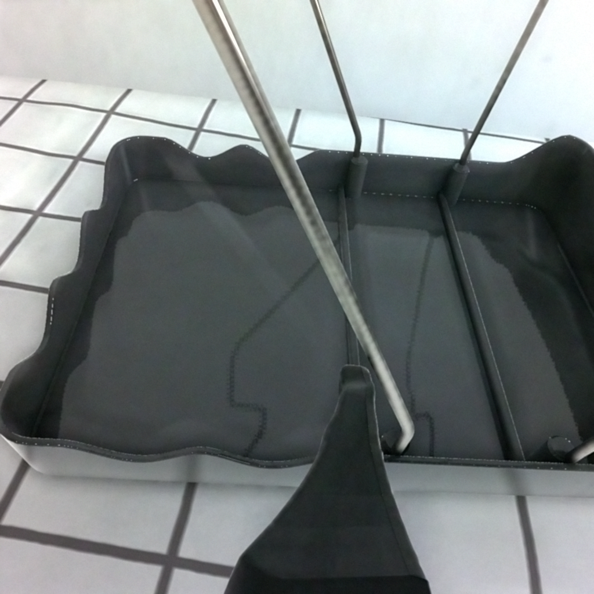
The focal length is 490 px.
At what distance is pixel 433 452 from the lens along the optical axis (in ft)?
0.48

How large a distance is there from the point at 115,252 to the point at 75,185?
0.05 metres

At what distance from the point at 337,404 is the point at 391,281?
100 mm

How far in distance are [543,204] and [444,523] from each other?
0.16 metres

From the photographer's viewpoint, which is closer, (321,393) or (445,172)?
(321,393)

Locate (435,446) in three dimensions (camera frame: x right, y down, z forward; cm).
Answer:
(4.2, 4.5, 14.7)

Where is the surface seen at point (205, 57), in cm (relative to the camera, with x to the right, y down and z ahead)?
(-4.8, -12.6, 25.6)

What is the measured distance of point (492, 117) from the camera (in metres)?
0.27

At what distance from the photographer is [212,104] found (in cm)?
26.9

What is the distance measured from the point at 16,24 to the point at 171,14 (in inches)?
3.25

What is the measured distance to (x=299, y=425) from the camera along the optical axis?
148 millimetres

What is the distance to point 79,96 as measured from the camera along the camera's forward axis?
26.1cm

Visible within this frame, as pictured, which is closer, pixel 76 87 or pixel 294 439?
pixel 294 439

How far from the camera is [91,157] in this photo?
231 mm

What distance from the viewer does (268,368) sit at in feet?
0.53

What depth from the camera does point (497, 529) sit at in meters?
0.14

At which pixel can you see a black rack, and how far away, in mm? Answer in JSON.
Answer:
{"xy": [222, 284], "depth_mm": 182}

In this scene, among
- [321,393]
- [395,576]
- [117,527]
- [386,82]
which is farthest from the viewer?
[386,82]
